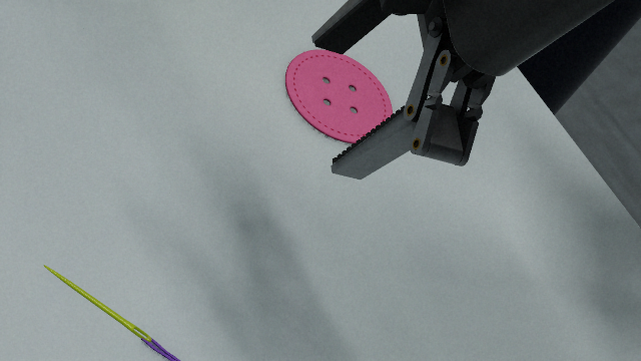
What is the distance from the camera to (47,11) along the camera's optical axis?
87.5cm

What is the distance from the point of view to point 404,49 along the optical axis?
100.9 cm

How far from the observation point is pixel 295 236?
85.4cm

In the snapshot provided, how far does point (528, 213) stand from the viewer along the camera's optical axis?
962 mm

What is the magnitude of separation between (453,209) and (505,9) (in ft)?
1.00

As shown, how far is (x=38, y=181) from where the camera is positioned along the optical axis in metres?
0.79

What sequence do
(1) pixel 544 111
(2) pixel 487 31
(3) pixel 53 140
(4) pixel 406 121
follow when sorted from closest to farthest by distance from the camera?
(2) pixel 487 31
(4) pixel 406 121
(3) pixel 53 140
(1) pixel 544 111

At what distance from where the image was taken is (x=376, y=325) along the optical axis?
839mm

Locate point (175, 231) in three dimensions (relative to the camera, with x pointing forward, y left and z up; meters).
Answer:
(0.815, 0.086, -0.030)

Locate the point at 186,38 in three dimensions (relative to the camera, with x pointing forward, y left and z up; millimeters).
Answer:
(916, 89, 95)

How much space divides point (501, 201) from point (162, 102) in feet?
0.82

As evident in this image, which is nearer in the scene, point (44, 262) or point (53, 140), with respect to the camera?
point (44, 262)

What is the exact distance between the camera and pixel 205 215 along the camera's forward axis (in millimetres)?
832

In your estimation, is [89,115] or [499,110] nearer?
[89,115]

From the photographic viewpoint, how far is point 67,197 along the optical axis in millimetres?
795

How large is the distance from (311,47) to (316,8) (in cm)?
4.2

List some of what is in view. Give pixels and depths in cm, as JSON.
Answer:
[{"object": "yellow needle", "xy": [147, 338], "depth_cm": 75.7}, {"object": "pink button", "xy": [307, 90], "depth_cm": 93.3}]

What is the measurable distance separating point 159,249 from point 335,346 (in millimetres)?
119
